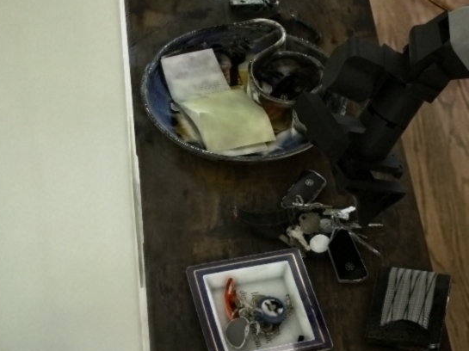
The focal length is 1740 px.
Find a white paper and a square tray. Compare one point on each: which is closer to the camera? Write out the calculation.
White paper: pixel (179, 73), depth ≈ 239.1 cm
Square tray: pixel (290, 274), depth ≈ 213.4 cm
Depths: 213.4 < 239.1
Closer: square tray
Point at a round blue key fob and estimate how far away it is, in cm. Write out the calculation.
Pixel: (264, 307)
Edges: (226, 337), (283, 301)
Apparent size = √((283 - 226)² + (337 - 301)²) = 67 px
True size ≈ 8.4 cm
Depth = focal length × true size / apparent size = 1740 × 8.4 / 67 = 218.1 cm
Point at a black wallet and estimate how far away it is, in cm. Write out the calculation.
Pixel: (416, 317)
Edges: (371, 302), (444, 316)
Apparent size = √((444 - 371)² + (316 - 302)²) = 74 px
True size ≈ 9.1 cm
Depth = focal length × true size / apparent size = 1740 × 9.1 / 74 = 214.0 cm
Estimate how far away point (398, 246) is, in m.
2.19
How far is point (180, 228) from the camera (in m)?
2.22
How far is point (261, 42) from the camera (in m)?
2.45
